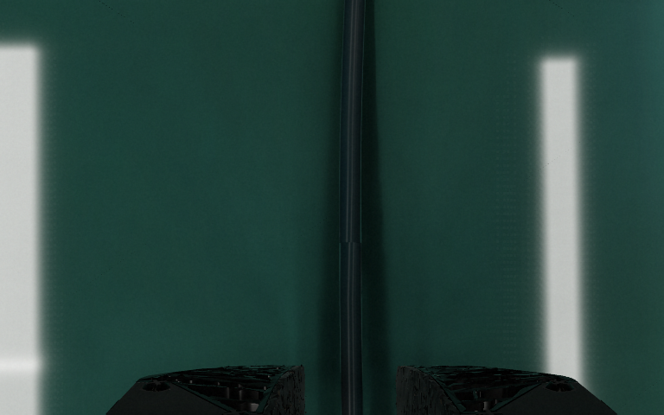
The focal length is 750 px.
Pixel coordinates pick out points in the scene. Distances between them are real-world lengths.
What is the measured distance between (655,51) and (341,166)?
8.8 cm

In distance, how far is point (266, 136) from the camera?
0.635 feet

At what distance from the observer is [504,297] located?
0.194m

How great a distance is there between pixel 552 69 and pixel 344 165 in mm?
61

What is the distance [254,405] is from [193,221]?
8.2 centimetres

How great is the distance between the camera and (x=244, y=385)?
5.19 inches

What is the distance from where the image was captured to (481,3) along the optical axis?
0.635 feet

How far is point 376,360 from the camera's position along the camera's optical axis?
0.636ft

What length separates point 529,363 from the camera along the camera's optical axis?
19.4cm

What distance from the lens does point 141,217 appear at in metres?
0.193

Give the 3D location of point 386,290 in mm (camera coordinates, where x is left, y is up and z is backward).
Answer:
(-14, -21, -194)

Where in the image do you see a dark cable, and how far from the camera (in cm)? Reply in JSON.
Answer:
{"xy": [352, 15], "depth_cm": 18.6}

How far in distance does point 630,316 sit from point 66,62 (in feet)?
0.525

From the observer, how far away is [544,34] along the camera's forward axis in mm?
194

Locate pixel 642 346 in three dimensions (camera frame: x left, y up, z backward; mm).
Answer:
(-81, -36, -194)
